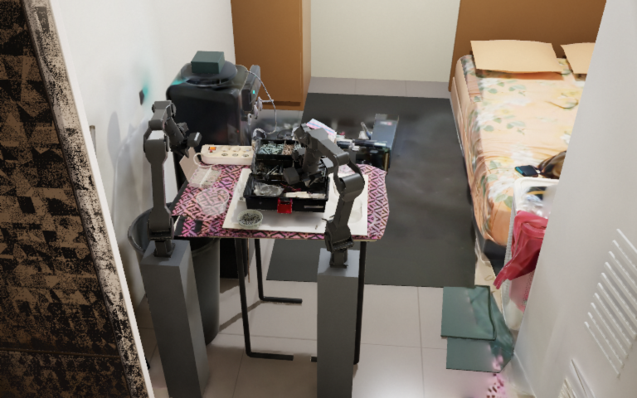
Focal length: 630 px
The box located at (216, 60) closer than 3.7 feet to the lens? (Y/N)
N
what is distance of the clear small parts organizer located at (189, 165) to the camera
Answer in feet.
8.3
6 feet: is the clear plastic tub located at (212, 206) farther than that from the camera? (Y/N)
Y
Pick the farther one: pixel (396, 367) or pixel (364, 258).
pixel (396, 367)
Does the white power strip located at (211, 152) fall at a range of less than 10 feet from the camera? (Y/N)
Y
